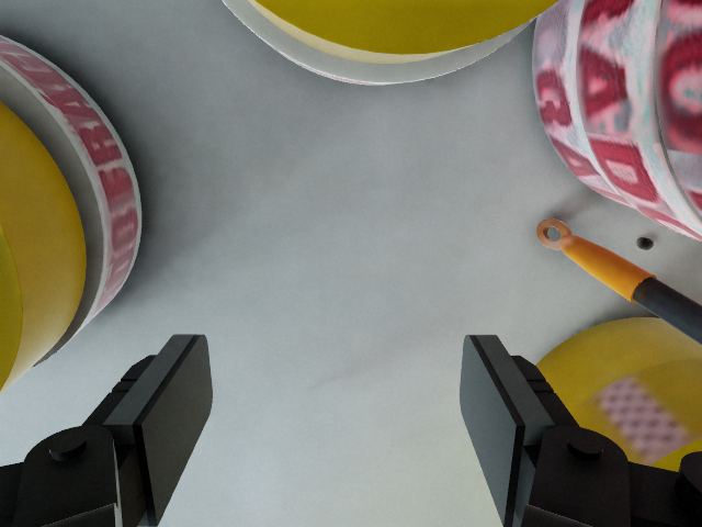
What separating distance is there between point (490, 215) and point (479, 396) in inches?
5.51

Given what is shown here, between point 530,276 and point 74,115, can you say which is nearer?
point 74,115

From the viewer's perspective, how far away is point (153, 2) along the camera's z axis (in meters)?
0.194

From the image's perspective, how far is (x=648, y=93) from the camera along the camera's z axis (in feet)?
0.430

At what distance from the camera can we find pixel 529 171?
223 millimetres

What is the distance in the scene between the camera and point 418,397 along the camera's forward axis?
0.856 ft

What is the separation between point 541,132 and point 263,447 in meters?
0.213

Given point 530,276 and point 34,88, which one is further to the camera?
point 530,276

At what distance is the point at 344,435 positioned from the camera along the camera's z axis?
26.7 centimetres

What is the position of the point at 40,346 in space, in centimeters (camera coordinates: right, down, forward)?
(-10.8, 2.9, 17.0)

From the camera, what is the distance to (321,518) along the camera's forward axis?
286 mm

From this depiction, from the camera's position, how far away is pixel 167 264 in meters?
0.230

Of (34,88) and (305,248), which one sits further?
(305,248)

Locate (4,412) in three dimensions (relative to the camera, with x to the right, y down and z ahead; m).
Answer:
(-0.180, 0.077, 0.253)

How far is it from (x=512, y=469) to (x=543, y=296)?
0.174 m

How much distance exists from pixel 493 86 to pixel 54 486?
0.674 ft

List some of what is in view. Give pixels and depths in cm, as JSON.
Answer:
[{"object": "red-lettered tape roll", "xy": [111, 187], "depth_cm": 19.1}]

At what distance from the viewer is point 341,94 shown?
0.208 m
